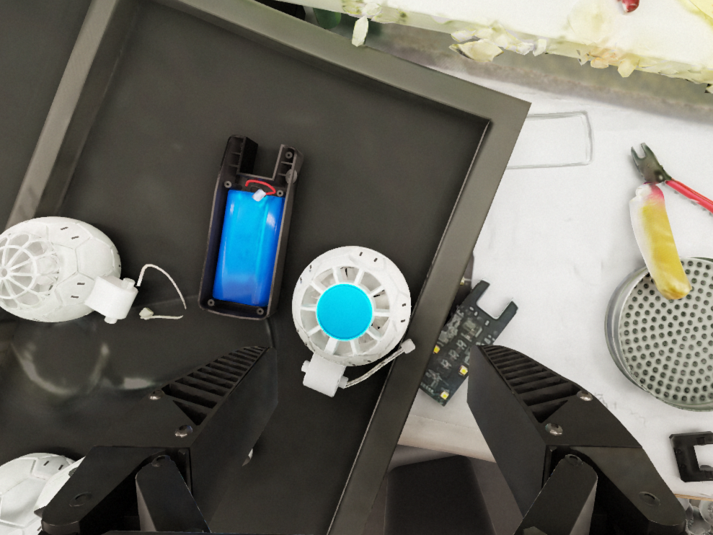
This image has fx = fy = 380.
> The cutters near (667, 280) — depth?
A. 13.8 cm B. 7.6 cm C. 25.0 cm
C. 25.0 cm
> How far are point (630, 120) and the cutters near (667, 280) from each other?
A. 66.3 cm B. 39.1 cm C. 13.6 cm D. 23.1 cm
C. 13.6 cm
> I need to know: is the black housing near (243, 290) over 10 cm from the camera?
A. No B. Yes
B. Yes
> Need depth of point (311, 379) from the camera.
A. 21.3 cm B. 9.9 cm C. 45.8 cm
A. 21.3 cm
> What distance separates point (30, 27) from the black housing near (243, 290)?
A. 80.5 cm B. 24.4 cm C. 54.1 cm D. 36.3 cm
B. 24.4 cm
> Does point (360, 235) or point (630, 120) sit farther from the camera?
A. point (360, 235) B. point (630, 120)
B. point (630, 120)
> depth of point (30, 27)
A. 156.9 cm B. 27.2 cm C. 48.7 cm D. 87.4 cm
B. 27.2 cm
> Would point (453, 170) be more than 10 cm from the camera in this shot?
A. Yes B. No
A. Yes
